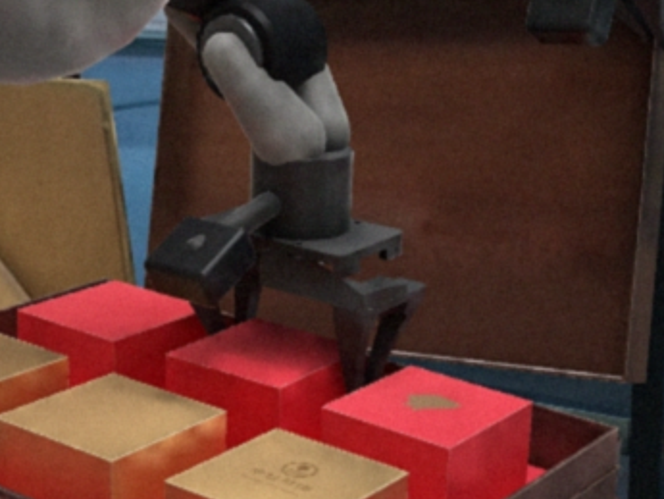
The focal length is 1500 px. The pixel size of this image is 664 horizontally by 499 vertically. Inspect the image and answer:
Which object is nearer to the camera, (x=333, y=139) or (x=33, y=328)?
(x=333, y=139)

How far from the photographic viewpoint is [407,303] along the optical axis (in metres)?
0.84

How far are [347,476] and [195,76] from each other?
1.728 ft

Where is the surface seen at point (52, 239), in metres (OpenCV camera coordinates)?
(-0.220, -0.007, 1.217)

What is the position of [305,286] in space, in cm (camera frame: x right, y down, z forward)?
(-1.5, 2.0, 82.6)

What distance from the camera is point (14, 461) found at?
2.474 feet

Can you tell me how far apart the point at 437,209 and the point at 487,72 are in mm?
98

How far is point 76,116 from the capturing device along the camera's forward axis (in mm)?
1173

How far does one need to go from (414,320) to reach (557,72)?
194mm

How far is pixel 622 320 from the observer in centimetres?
93.4

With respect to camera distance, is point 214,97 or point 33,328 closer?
point 33,328

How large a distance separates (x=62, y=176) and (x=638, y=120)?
477 millimetres

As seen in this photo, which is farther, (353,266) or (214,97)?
(214,97)

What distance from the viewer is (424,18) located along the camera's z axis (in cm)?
103.9

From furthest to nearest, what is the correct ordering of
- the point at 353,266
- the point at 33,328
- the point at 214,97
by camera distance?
1. the point at 214,97
2. the point at 33,328
3. the point at 353,266

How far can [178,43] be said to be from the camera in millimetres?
1147

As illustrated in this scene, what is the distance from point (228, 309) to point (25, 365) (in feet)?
1.02

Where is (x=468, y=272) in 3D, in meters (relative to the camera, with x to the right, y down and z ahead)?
(0.091, 0.015, 1.003)

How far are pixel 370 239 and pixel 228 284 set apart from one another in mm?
98

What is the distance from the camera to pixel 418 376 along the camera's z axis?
2.706 feet

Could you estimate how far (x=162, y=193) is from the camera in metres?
1.14

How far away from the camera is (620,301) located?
0.94 m

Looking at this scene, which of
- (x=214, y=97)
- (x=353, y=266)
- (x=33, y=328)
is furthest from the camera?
(x=214, y=97)
